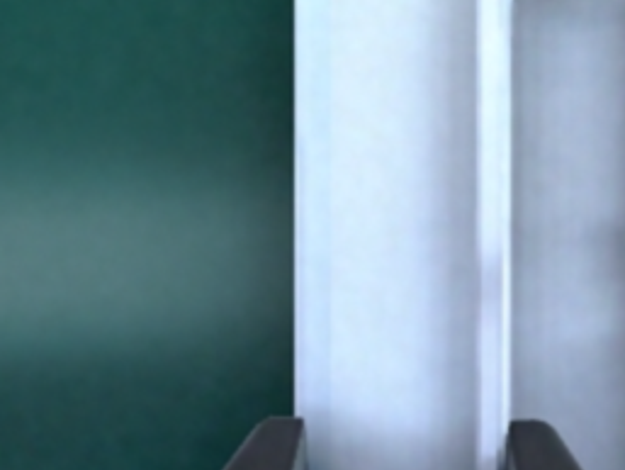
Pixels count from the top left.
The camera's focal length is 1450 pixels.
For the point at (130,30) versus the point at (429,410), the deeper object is the point at (130,30).
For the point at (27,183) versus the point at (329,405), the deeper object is the point at (27,183).
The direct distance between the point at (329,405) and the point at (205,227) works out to 3.4 centimeters.
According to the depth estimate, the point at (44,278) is 14.1 centimeters from the camera.
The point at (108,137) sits 14.0 centimeters from the camera.
